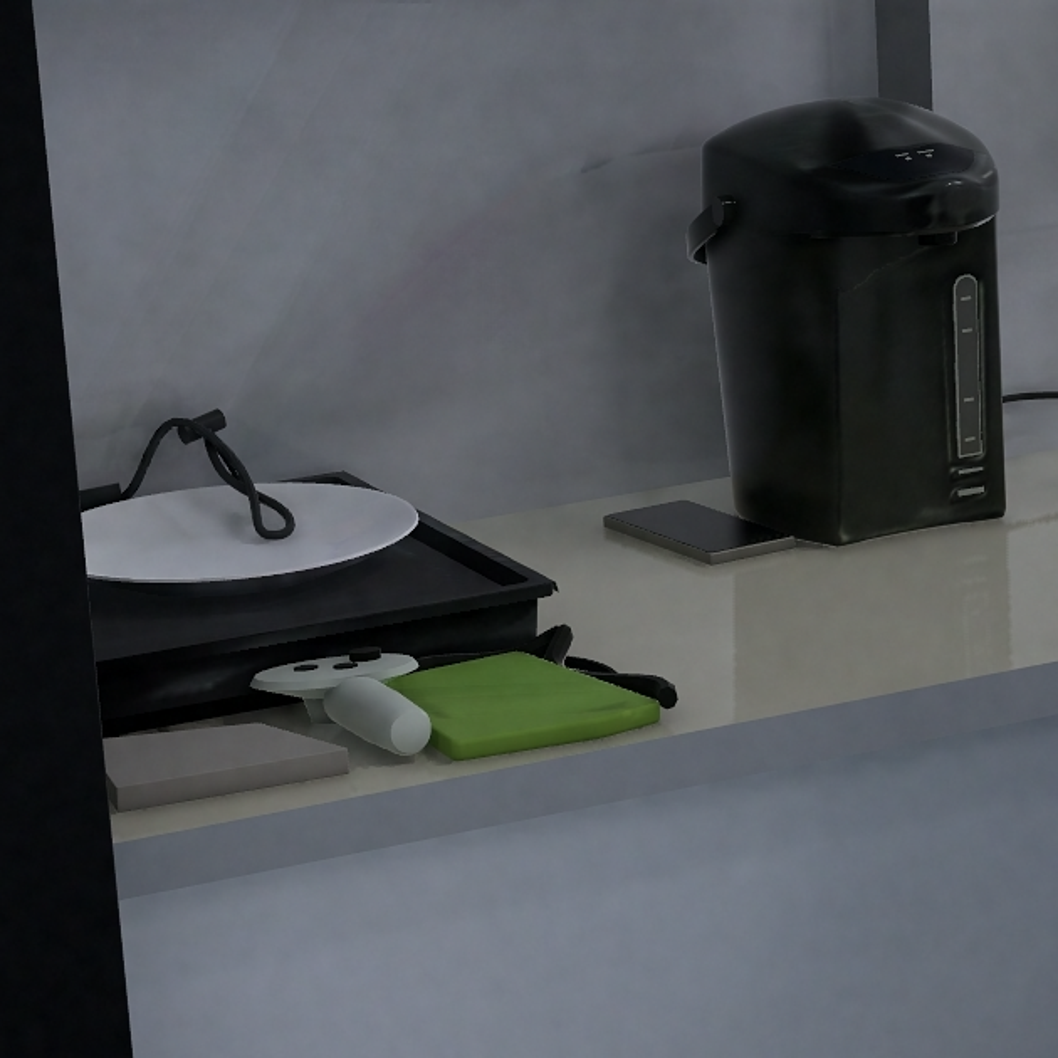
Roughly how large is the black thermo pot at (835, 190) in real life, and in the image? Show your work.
Real size ≈ 32.9 cm
Edges: (841, 97), (849, 545)
Apparent size = √((849 - 841)² + (545 - 97)²) = 448 px
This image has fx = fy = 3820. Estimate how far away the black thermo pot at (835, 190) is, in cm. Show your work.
Depth = focal length × real size / apparent size = 3820 × 32.9 / 448 = 280.5 cm
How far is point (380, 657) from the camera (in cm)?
249.3
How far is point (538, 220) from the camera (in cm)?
294.8
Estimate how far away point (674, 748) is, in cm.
239.5
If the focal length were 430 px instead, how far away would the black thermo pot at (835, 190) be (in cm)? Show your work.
Depth = focal length × real size / apparent size = 430 × 32.9 / 448 = 31.6 cm
